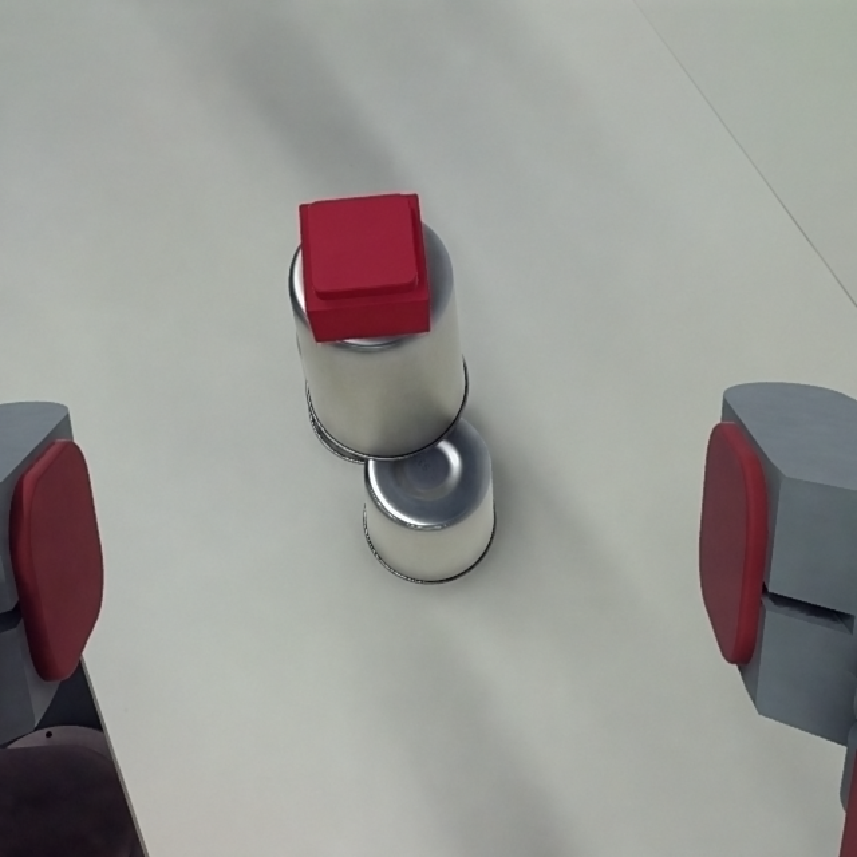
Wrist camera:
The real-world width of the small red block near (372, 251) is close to 3.1 centimetres.
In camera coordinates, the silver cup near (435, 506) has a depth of 29.4 centimetres.
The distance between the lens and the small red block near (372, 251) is 20.6 centimetres.
